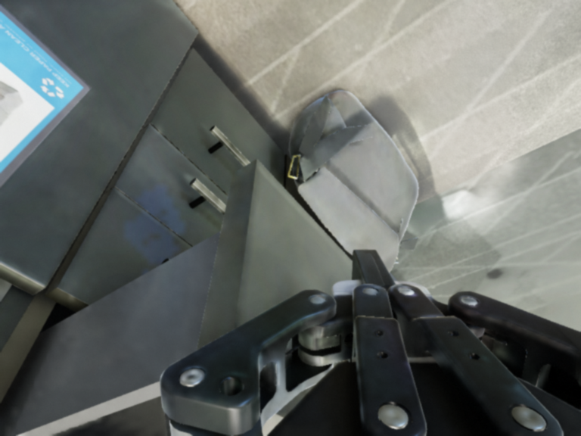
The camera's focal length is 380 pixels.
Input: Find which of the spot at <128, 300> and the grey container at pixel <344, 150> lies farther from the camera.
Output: the grey container at pixel <344, 150>
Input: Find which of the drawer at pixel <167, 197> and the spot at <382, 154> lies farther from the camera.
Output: the spot at <382, 154>
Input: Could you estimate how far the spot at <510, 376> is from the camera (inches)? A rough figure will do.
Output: around 3 inches
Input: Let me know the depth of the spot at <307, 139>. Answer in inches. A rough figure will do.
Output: around 29 inches
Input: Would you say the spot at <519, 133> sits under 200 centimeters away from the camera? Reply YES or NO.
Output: YES
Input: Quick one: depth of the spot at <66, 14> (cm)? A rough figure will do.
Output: around 48 centimeters
